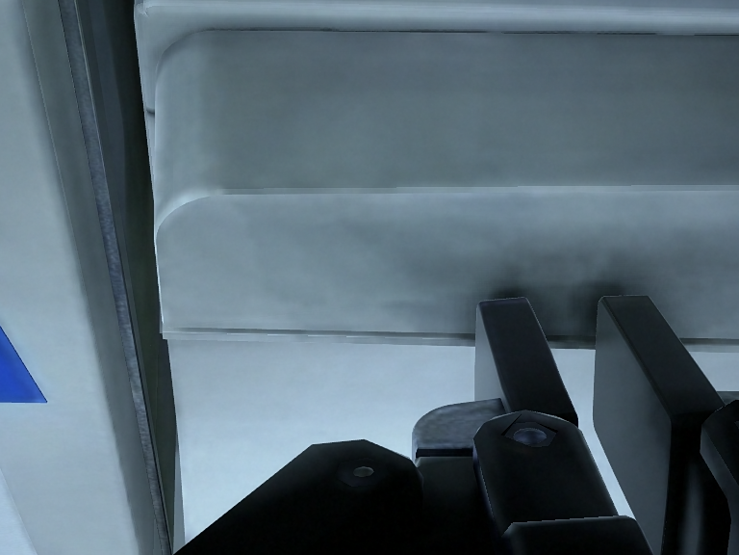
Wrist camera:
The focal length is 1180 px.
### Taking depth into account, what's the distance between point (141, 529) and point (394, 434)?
About 0.178 metres apart.

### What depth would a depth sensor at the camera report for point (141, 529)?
Depth: 0.391 metres.

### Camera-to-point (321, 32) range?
Point (321, 32) sits about 0.174 metres away.

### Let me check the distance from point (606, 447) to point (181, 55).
It comes to 0.083 metres.

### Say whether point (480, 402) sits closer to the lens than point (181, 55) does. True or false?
True.

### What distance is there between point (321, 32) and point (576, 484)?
Approximately 0.086 metres.

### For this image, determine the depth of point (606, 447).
It's 0.166 metres away.

